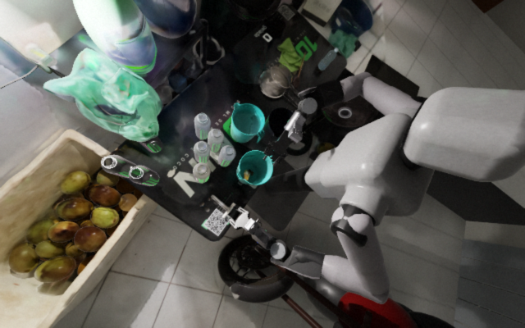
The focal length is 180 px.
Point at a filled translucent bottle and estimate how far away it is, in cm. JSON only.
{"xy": [218, 136], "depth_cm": 73.6}
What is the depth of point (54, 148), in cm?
87.2
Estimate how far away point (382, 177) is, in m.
0.420
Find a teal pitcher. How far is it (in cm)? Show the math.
Location: (249, 121)
Edges: (247, 141), (248, 103)
Apparent size = √((248 − 247)² + (141 − 103)²) = 38 px
Physical size ≈ 18.3 cm
Depth = focal length × physical size ÷ apparent size = 180 × 18.3 ÷ 38 = 86.7 cm
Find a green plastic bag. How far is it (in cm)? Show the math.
Location: (120, 102)
Edges: (93, 122), (124, 68)
Apparent size = √((124 − 93)² + (122 − 68)²) = 62 px
Physical size ≈ 21.5 cm
Depth = focal length × physical size ÷ apparent size = 180 × 21.5 ÷ 62 = 62.4 cm
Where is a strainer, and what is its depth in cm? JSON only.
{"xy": [280, 78], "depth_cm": 102.3}
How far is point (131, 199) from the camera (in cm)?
114.8
